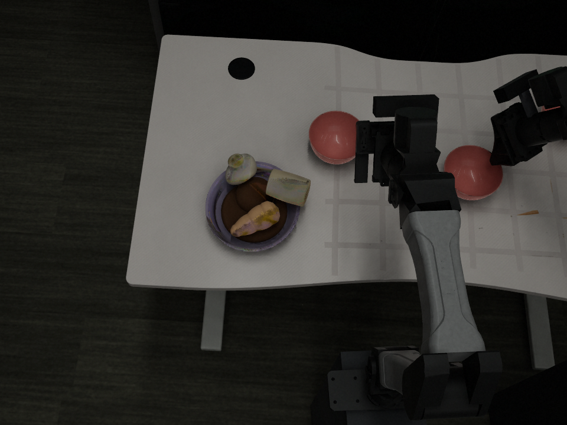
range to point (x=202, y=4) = 180 cm
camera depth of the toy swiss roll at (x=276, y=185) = 124 cm
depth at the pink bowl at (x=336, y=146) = 137 cm
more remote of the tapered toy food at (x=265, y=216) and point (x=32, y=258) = Point (x=32, y=258)
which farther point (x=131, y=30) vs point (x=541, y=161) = Point (x=131, y=30)
